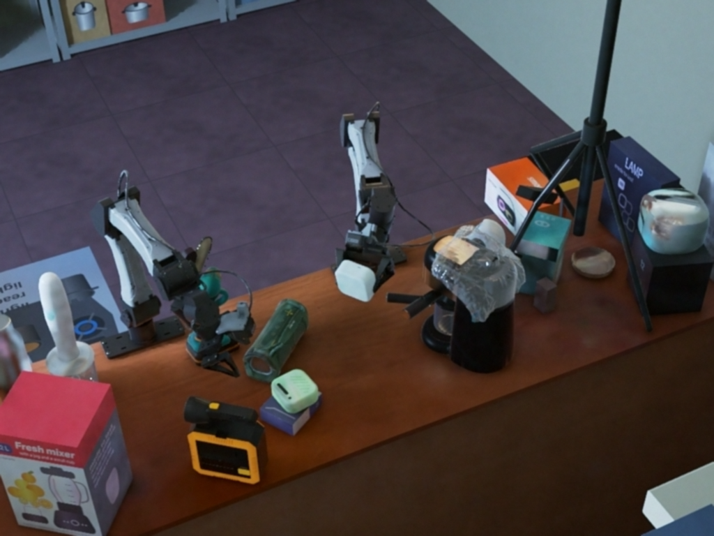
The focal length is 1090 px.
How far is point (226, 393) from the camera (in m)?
2.56
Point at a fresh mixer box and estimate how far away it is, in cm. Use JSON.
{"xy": [74, 492], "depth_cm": 215.9}
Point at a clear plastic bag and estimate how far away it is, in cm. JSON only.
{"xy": [467, 257], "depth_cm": 243.7}
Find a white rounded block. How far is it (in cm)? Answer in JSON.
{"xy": [354, 276], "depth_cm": 245.9}
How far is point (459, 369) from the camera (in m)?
2.60
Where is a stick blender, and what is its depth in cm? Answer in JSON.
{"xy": [67, 347], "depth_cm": 245.4}
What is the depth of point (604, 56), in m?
2.35
